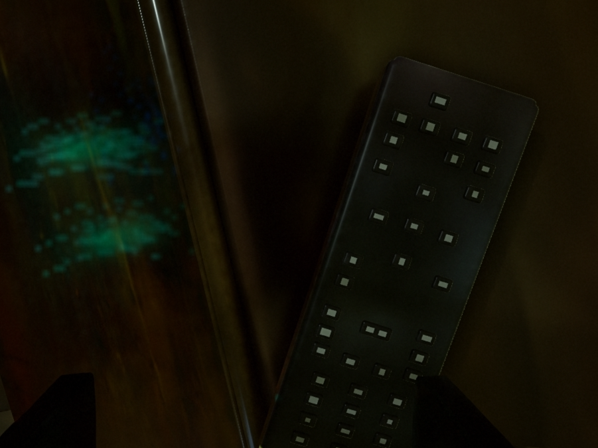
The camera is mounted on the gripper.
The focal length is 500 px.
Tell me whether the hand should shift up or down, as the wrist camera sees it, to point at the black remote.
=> Shift up, then it points at the black remote.
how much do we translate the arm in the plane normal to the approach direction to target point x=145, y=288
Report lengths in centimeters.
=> Move the gripper 5.1cm left and 0.3cm up.
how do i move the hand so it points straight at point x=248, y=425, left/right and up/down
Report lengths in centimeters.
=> The offset is 0.3cm left and 4.7cm down.
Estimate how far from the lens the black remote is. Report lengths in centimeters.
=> 16.7cm, roughly.
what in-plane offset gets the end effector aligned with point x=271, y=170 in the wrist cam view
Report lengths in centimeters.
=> Shift it 0.6cm right and 5.7cm up.
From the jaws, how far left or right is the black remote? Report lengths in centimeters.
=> For the black remote: 4.7cm right.
